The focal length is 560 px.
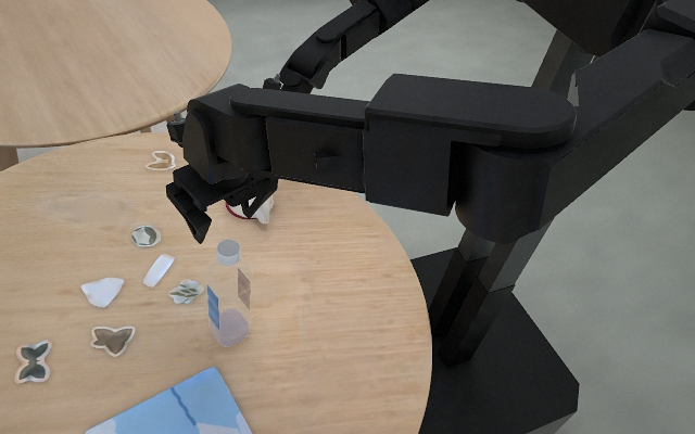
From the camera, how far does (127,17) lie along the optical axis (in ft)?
5.034

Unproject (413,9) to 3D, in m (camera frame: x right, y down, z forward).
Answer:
(0.144, -0.455, 1.227)

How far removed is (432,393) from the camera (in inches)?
58.24

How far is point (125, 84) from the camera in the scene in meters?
1.331

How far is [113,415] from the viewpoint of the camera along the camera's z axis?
0.801 m

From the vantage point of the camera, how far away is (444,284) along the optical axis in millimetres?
1455

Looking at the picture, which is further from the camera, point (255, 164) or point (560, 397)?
point (560, 397)

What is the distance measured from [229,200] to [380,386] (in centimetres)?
41.8

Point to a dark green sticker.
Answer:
(32,354)

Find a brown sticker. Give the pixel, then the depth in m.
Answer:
[109, 336], 0.880 m

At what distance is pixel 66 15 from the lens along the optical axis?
1.497 meters

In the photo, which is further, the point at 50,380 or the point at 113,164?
the point at 113,164

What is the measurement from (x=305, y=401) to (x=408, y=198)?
1.585 ft

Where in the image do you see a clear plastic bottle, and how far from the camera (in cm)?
[225,322], 84.1 cm

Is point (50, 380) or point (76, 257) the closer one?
point (50, 380)

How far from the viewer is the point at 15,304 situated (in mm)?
897

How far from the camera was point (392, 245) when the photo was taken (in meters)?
1.103

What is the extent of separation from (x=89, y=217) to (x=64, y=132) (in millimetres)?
260

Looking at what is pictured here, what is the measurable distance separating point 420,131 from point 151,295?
25.95 inches

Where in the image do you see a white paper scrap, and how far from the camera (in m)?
(108, 285), 0.943 m

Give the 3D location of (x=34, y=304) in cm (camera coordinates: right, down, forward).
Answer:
(-50.4, 14.1, 90.2)
